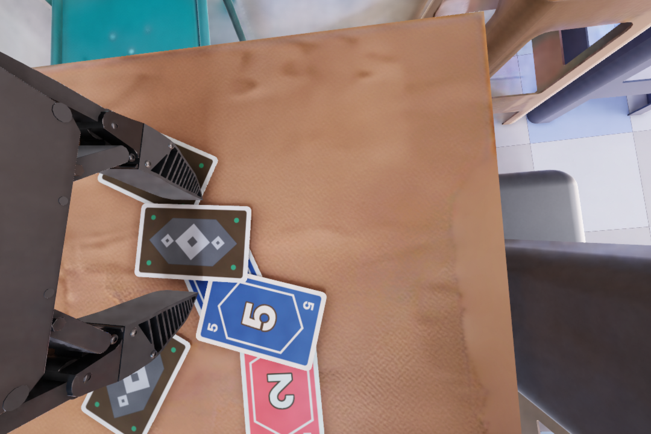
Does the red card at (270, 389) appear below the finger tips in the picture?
yes
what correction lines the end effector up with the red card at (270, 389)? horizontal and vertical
60mm right; 99mm down
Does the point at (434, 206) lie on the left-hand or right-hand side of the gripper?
right
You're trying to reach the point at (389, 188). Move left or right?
right
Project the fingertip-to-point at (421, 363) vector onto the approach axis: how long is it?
13mm
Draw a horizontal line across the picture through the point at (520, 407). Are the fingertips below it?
no
